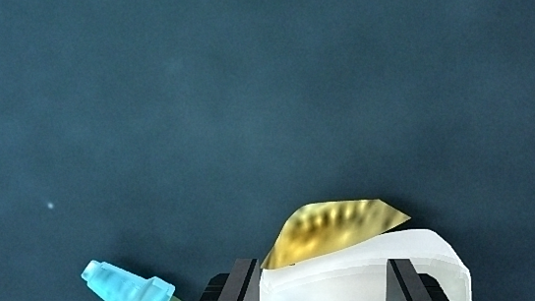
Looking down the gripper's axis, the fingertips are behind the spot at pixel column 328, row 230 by 3.6in.
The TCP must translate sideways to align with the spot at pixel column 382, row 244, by 1.2in to the right.
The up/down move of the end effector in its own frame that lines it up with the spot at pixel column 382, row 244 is 0.5in down.
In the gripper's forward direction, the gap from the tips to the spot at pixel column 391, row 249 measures 3.2in.
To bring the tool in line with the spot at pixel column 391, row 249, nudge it right.
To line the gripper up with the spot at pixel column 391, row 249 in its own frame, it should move 1.3in to the right and 0.5in down.
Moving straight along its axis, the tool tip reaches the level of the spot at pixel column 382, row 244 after 3.6in.
